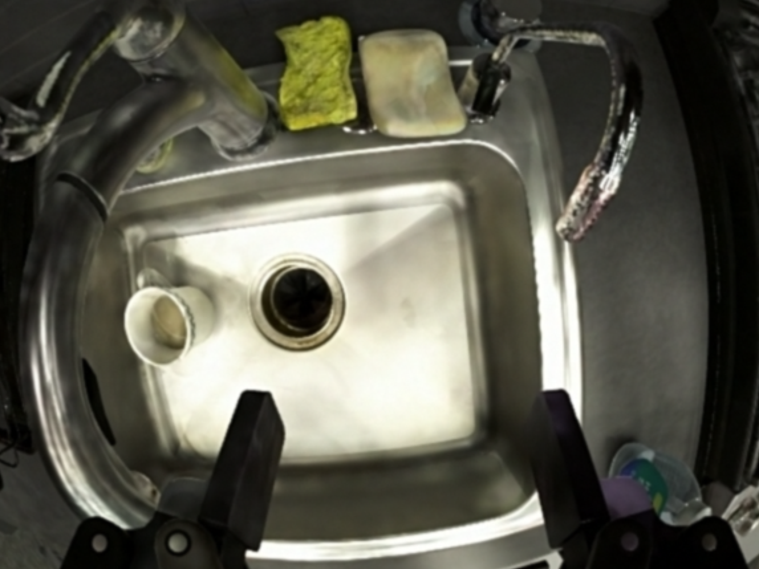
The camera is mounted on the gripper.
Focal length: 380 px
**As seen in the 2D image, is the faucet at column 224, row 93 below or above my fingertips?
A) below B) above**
B)

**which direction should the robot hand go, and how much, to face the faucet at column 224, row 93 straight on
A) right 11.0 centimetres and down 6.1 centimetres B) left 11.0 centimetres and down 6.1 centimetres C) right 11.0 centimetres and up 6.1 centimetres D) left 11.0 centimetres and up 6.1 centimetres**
D)

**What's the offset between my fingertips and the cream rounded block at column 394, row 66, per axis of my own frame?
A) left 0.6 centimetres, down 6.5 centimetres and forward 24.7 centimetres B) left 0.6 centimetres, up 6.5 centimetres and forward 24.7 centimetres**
B)

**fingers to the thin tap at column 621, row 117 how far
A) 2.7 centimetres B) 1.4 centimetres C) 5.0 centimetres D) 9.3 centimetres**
D)

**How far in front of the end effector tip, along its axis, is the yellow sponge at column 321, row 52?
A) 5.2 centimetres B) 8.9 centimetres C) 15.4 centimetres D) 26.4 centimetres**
D)

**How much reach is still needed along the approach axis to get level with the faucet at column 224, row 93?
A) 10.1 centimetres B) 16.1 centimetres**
B)

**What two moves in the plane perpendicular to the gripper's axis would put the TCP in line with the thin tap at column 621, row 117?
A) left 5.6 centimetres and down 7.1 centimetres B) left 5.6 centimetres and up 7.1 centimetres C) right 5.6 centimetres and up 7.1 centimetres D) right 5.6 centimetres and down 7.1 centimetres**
C)

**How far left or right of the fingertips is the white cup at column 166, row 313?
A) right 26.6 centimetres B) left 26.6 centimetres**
B)

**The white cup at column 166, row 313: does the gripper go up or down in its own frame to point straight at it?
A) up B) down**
B)

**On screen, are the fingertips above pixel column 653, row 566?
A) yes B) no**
A)

